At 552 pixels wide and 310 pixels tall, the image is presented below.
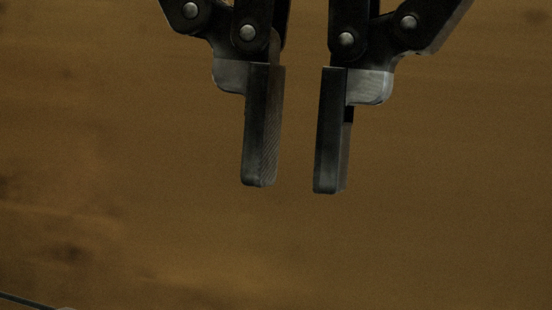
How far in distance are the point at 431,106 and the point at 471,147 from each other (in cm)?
10.7

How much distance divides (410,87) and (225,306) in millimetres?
583

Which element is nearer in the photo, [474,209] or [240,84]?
[240,84]

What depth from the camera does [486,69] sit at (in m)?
2.112

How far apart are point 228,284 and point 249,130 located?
1.979 meters

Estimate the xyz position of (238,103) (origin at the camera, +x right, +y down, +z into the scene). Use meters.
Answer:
(-0.076, -0.104, 2.284)

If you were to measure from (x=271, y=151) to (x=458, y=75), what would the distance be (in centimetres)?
181.6

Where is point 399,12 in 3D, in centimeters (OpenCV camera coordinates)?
(3.6, -4.1, 32.8)

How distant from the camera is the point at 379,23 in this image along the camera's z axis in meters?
0.335

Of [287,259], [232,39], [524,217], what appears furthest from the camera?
[287,259]

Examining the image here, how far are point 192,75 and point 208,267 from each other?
393 millimetres

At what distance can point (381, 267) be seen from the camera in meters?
2.190

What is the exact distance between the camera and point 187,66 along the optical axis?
232.0cm

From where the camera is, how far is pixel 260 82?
0.341m

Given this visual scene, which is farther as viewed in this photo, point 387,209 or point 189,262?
point 189,262

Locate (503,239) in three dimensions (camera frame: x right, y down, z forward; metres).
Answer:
(0.421, 0.156, 2.109)

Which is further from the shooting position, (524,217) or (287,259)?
(287,259)

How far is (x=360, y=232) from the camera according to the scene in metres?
2.203

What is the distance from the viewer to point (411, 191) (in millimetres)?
2166

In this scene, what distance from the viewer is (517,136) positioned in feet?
6.874

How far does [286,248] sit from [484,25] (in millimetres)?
581

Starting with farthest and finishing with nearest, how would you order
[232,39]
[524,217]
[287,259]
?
[287,259] → [524,217] → [232,39]

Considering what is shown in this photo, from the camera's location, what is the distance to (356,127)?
2.200m
